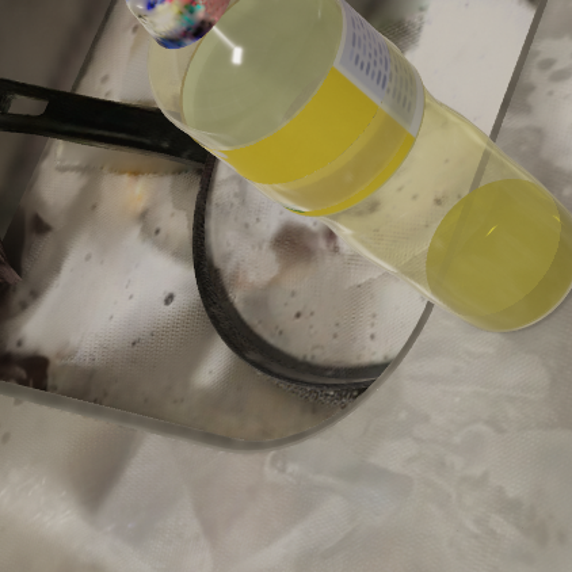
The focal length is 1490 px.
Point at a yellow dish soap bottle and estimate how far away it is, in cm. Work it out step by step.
Position in the image: (366, 168)
Opposite edges: (295, 212), (412, 65)
Span in the image = √((412 − 295)² + (212 − 65)²) = 188 px
Actual span ≈ 6.4 cm
Distance = focal length × actual span ÷ span in the image = 1490 × 6.4 ÷ 188 = 50.7 cm
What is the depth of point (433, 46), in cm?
87.8
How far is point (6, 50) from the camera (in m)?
1.054
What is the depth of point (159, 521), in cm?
67.2
